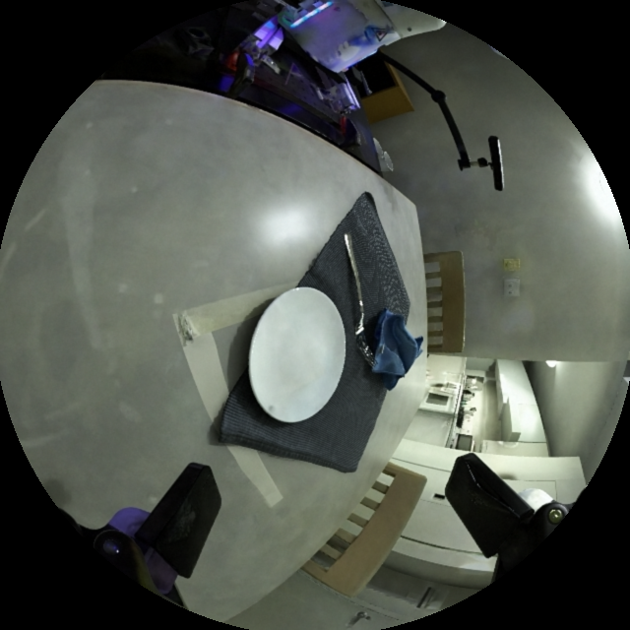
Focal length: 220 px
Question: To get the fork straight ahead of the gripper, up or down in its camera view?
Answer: Up.

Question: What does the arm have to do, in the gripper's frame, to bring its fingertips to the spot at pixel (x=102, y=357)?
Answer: Left: 14.2 centimeters, up: 3.0 centimeters and forward: 2.5 centimeters.

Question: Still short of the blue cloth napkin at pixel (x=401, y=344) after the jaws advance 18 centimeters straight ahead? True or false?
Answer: True.

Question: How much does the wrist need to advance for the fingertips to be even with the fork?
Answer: About 25.4 centimeters.

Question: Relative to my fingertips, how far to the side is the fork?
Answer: Right: 5.8 centimeters.

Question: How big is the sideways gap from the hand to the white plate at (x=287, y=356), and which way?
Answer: Left: 3.3 centimeters.

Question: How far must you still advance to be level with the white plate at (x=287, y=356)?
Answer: About 13.7 centimeters.

